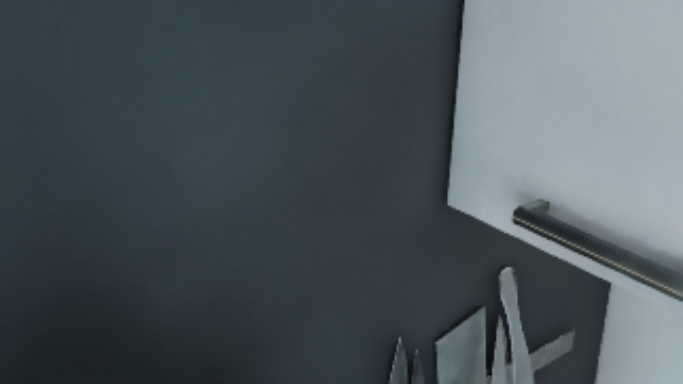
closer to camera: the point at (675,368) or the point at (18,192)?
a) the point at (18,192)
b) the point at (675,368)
a
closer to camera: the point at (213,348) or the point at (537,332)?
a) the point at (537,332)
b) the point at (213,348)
b
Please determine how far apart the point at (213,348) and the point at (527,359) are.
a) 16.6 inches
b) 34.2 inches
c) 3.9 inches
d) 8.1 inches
a
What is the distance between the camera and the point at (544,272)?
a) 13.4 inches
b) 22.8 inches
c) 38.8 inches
c
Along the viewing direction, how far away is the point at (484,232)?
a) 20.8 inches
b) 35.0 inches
b
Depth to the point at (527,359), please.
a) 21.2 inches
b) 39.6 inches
b
